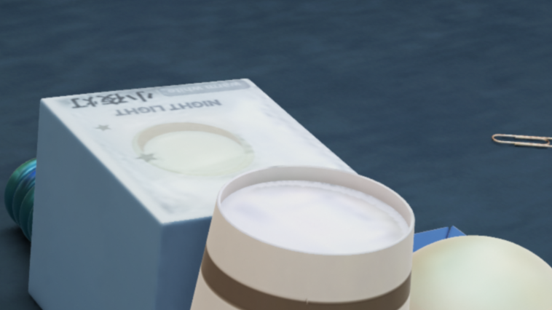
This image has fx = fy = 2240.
Q: distance between the surface at (261,195) and the paper clip at (534,138) (inches)? Round it. Reply in plain English. They're about 11 in apart.
Compute the depth of the paper clip at (534,138) in camera coordinates. Give it in inches. Round it. Reply in plain English. Somewhere near 34 in.
Who's farther from the camera here, the surface at (261,195) or the surface at (18,209)? Reply in plain English. The surface at (18,209) is further away.
distance camera the surface at (234,68)
Give it in inches. Round it. Reply in plain English. Around 35 in.
Estimate the distance that separates the surface at (160,192) and the surface at (308,206). Give it in inches. Round it. Reply in plain English. Estimated: 2 in.
Is the surface at (160,192) at less than 50 in from the camera? Reply YES or NO. YES.
So how far away from us is the surface at (132,284) in this picture (inches)? Round it. Reply in plain English. 25 in from the camera.
Depth reading at the surface at (308,206) (inches)? Round it. Reply in plain English. It's roughly 24 in from the lens.
